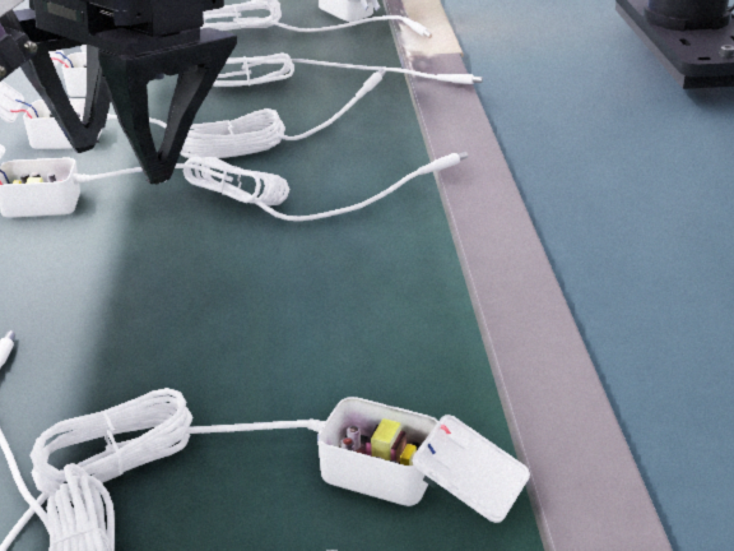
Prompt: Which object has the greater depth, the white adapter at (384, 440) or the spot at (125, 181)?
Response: For the white adapter at (384, 440) versus the spot at (125, 181), the deeper object is the spot at (125, 181).

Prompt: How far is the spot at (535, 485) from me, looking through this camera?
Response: The spot at (535, 485) is at a depth of 0.439 m.

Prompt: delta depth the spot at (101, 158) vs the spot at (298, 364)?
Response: Relative to the spot at (298, 364), the spot at (101, 158) is further back by 0.198 m.

